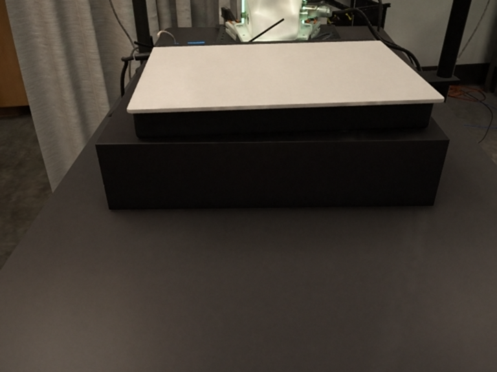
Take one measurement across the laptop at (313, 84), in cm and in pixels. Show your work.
Actual size ≈ 33.8 cm
Edge pixels: (134, 91), (425, 81)
Apparent size = √((425 − 134)² + (91 − 81)²) = 291 px
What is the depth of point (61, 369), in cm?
38.6
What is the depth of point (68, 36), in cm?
148.8
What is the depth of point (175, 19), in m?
1.588
